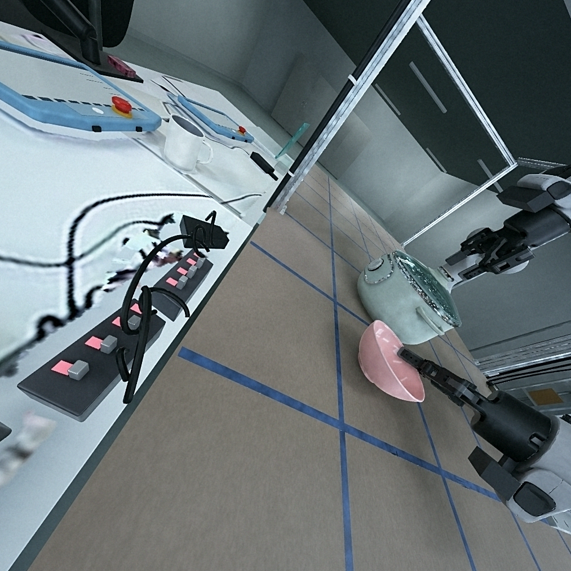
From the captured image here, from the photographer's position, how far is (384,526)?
21.6 cm

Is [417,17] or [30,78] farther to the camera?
[30,78]

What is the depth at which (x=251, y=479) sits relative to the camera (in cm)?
16.9

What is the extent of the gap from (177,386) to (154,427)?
3.1cm

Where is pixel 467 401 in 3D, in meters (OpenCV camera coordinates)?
(0.261, 0.165, 0.269)

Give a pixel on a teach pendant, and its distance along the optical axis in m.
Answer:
(55,89), 0.349 m

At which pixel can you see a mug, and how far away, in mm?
(180, 133), 442 mm

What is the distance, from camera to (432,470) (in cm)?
31.1

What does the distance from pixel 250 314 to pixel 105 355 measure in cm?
15.6

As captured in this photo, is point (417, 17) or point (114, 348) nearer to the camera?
point (114, 348)

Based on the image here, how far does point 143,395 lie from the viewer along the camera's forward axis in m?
0.704

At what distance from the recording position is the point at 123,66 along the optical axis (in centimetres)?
58.8

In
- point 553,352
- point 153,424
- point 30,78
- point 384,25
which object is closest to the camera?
point 153,424

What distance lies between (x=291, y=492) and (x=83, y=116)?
64.9cm

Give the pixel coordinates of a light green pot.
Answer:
(423, 323)

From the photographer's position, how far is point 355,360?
14.13 inches

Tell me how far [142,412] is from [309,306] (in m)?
0.278

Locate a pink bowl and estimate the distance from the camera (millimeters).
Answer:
[398,385], 264 millimeters

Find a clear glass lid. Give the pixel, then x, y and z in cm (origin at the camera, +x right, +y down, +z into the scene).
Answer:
(428, 276), at (34.0, -2.3, 44.2)

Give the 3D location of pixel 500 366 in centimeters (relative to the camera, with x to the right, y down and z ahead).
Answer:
(94.5, 35.3, 82.1)

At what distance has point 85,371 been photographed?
161 mm

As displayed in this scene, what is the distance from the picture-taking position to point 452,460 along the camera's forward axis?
0.361 meters
